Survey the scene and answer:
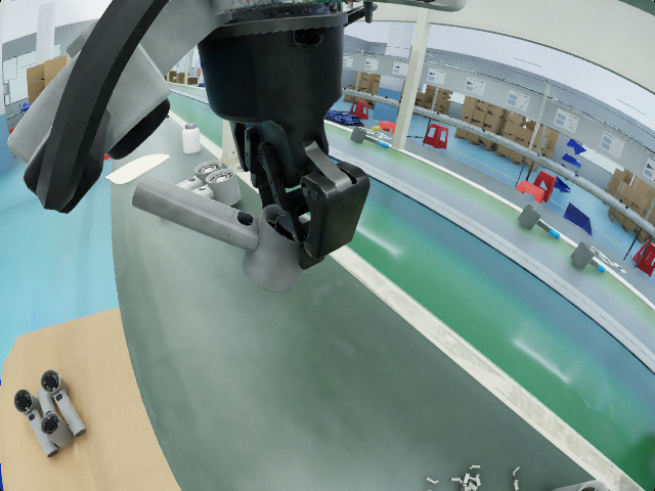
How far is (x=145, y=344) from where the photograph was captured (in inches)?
9.91

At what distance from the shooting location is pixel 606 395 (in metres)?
0.231

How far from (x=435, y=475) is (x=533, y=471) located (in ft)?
0.387

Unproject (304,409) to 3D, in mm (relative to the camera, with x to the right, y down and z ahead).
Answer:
(-21, 151, 228)

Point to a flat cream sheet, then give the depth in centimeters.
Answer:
(145, 164), 65.2 centimeters

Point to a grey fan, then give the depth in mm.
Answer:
[48,397], 331 mm

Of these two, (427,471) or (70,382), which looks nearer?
(427,471)

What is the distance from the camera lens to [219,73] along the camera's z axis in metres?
0.101

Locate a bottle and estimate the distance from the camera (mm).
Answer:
(193,145), 725 mm

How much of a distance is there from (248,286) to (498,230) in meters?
0.602

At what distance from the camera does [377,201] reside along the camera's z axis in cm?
62.7

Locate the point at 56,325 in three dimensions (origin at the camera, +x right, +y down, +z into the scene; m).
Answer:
(-0.755, 0.224, 0.501)

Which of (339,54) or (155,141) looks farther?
(155,141)

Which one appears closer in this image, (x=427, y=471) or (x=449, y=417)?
(x=427, y=471)

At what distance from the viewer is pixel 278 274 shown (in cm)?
22.0

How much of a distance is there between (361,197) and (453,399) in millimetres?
243

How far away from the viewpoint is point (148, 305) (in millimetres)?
295

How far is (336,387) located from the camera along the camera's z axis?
0.822 feet

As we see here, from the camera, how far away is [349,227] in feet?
0.508

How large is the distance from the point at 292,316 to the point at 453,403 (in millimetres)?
206
